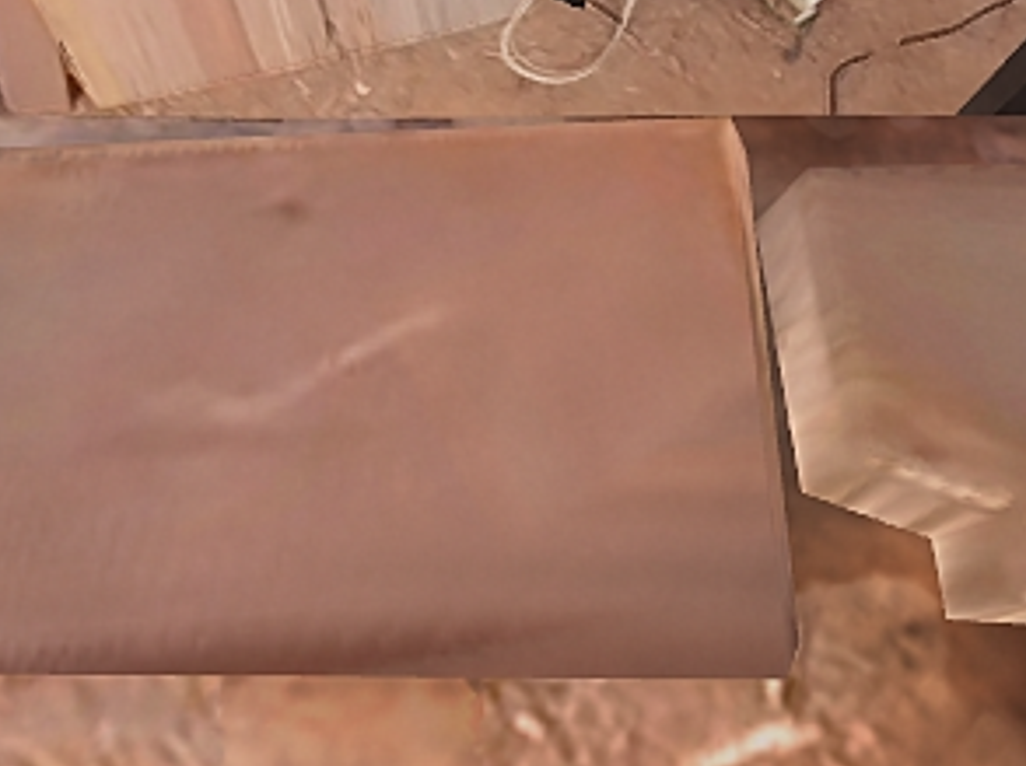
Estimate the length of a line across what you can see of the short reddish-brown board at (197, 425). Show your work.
Physical size ≈ 13.0 cm
Opposite edges: (197, 140), (197, 675)
Size in the image = 675 - 140 = 535 px
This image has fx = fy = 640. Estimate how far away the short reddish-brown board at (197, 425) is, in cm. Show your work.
Distance from the camera = focal length · physical size / size in the image = 640 · 13.0 / 535 = 15.6 cm
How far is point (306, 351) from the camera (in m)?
0.151
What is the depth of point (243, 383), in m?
0.148
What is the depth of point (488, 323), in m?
0.154
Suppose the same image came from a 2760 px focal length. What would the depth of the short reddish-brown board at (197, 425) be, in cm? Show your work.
Distance from the camera = focal length · physical size / size in the image = 2760 · 13.0 / 535 = 67.1 cm
